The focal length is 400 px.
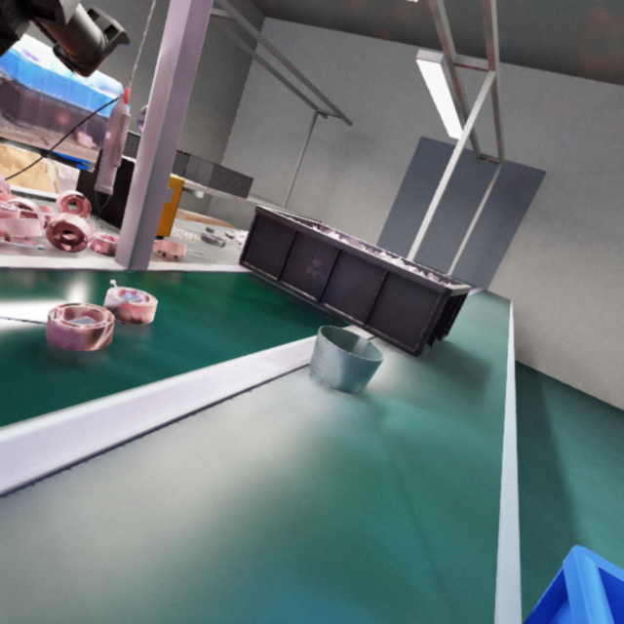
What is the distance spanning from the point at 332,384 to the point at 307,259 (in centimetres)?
43.1

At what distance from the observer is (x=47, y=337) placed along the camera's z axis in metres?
0.371

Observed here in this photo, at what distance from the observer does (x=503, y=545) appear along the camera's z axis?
0.332m

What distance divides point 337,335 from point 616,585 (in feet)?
1.238

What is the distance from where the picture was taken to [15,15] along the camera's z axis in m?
0.581

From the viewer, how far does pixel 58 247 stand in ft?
2.003

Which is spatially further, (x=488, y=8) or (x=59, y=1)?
(x=488, y=8)

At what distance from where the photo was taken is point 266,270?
3.077 ft

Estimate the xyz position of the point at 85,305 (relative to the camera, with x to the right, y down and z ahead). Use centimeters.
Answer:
(-23.0, -0.6, 40.7)

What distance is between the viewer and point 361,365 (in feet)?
1.624

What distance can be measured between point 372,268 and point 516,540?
1.800ft

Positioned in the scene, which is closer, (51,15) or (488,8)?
(51,15)

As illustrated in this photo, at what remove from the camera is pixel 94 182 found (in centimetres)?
86.3

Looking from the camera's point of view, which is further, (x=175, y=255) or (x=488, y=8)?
(x=488, y=8)

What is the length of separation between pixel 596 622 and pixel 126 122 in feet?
3.005

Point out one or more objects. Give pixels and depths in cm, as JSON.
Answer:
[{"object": "pink ring", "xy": [66, 199], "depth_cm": 76.8}, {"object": "pink short cylinder", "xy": [61, 219], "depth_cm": 58.3}, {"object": "round tub", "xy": [344, 357], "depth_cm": 49.2}, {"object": "black crate", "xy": [311, 257], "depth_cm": 87.8}, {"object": "pink housing", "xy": [66, 330], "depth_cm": 36.0}]

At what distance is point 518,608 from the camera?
0.899 feet

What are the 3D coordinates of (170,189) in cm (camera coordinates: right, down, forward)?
(-31.1, -26.9, 88.1)
